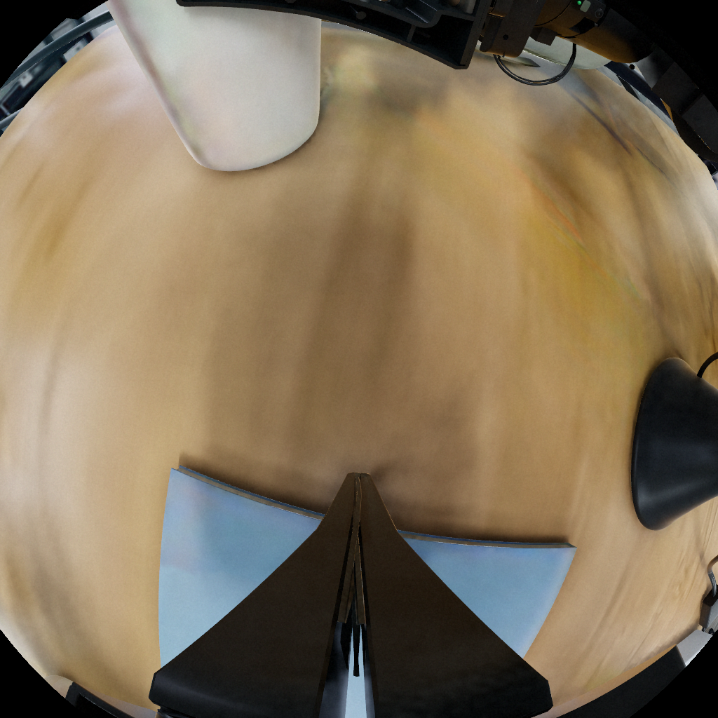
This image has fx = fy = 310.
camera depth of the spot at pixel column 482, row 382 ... 11 centimetres
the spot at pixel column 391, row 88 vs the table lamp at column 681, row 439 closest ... the table lamp at column 681, row 439
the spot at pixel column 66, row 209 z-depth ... 11 centimetres
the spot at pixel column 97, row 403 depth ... 10 centimetres
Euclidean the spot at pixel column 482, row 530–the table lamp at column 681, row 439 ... 11 centimetres
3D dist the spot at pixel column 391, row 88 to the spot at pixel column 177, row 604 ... 28 centimetres
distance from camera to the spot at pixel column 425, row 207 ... 12 centimetres
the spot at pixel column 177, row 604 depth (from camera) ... 8 centimetres
